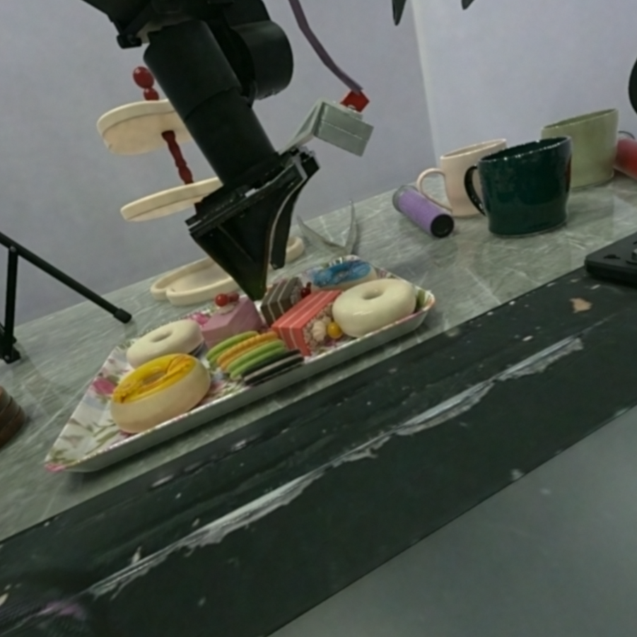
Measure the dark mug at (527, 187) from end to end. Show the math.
Physical size ≈ 11.6 cm
Edge pixels: (470, 200), (571, 179)
Apparent size = √((571 − 470)² + (200 − 179)²) = 103 px
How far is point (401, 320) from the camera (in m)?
0.257
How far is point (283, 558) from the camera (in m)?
0.142
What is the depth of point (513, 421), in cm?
16.9
